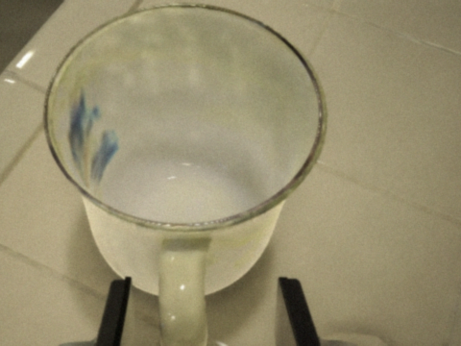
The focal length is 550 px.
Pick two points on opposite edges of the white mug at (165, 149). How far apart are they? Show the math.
Physical span ≈ 10.4 cm
Endpoints: (101, 254), (248, 16)
Span in pixels = √((248 - 101)² + (254 - 16)²) = 280 px
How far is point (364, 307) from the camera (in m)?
0.248
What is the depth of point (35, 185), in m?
0.277
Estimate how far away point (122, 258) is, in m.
0.204
